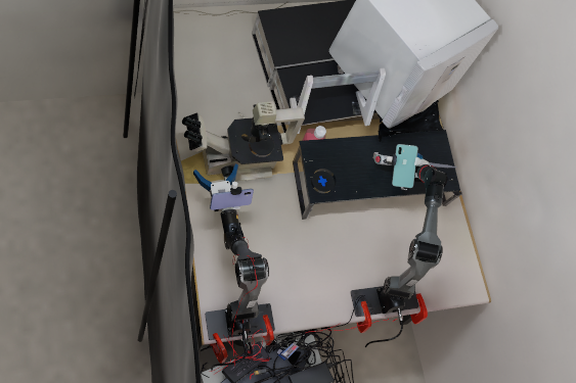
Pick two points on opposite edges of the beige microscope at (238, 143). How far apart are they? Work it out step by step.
Physical size ≈ 37.7 cm
Opposite edges: (196, 151), (296, 134)
Apparent size = √((296 - 196)² + (151 - 134)²) = 101 px
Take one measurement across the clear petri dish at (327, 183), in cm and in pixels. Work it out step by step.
Physical size ≈ 9.3 cm
Opposite edges: (314, 171), (332, 189)
Apparent size = √((332 - 314)² + (189 - 171)²) = 25 px
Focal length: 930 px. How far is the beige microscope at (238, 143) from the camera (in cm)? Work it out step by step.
Depth = focal length · physical size / apparent size = 930 · 37.7 / 101 = 347.1 cm
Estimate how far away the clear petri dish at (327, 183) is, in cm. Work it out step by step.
Depth = focal length · physical size / apparent size = 930 · 9.3 / 25 = 346.0 cm
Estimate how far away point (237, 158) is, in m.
3.333
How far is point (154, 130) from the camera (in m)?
3.165
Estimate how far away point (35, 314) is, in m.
3.912
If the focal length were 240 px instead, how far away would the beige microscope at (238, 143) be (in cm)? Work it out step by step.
Depth = focal length · physical size / apparent size = 240 · 37.7 / 101 = 89.6 cm
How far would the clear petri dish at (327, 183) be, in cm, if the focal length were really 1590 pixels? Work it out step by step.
Depth = focal length · physical size / apparent size = 1590 · 9.3 / 25 = 591.5 cm
